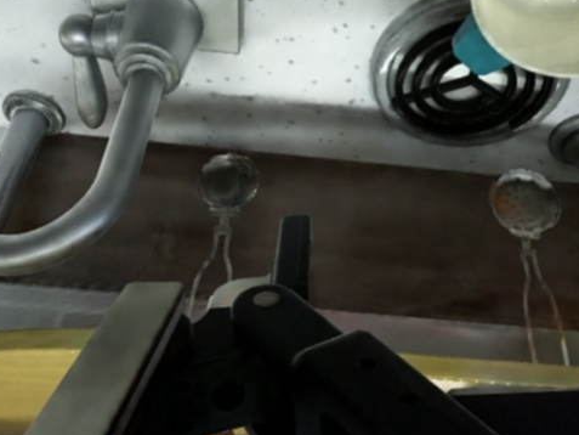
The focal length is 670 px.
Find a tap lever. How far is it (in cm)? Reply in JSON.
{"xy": [78, 40], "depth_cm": 38.1}
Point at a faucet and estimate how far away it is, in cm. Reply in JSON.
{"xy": [146, 35], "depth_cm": 36.1}
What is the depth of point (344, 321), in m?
0.41
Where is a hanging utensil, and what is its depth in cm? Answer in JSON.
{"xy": [511, 208], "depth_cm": 43.9}
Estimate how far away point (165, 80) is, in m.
0.37
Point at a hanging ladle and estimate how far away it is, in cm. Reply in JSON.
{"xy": [231, 191], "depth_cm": 42.9}
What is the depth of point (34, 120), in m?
0.48
